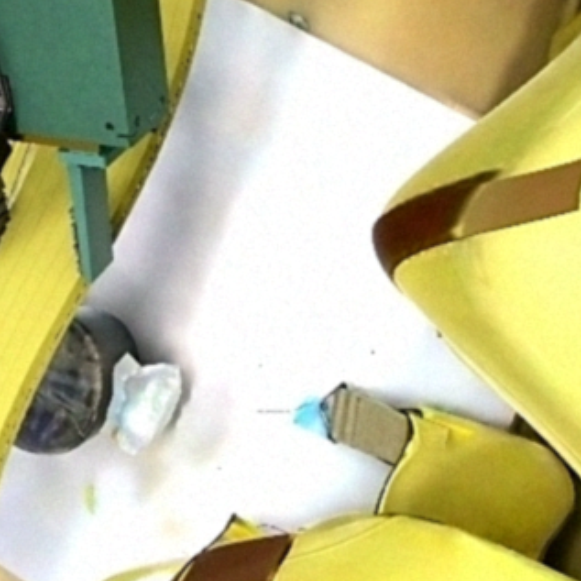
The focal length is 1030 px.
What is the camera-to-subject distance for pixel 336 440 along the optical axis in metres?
0.715

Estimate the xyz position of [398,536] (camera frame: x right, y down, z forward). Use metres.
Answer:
(0.060, 0.136, 0.584)

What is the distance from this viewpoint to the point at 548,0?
659 millimetres

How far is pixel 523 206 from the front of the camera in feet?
1.496

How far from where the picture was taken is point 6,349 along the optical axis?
0.542 meters

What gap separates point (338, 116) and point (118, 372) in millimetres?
236

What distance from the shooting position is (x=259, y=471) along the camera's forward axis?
0.748 metres

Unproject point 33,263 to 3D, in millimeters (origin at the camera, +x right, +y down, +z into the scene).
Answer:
(-140, -15, 563)

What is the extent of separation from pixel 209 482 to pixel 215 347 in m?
0.099

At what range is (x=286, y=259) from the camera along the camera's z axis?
0.728 m

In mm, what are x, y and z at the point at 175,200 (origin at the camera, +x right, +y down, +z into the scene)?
(-85, -66, 753)

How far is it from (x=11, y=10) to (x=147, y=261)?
0.320 m

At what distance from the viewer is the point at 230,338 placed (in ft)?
2.452

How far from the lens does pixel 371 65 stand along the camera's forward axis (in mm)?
701

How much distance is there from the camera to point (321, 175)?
71.5cm
